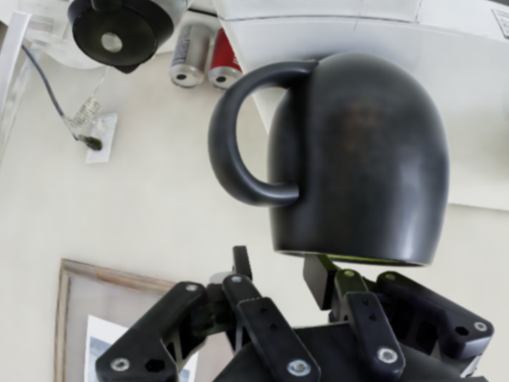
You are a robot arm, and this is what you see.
In the picture from the camera on the wrist, what's the up/down difference between the silver soda can at column 187, row 69 and the gripper's direction line (millimetres)?
179 mm up
In the picture from the camera on the wrist, what's the up/down difference between the spot at pixel column 449, row 258 and the gripper's direction line (millimetres)?
97 mm down
In the picture from the camera on the wrist, what's the up/down difference between the spot at pixel column 102, row 14 and the gripper's direction line (millimetres)?
193 mm up
how much further does the gripper need to advance to be level with the silver soda can at column 187, row 69
Measure in millimetres.
approx. 394 mm
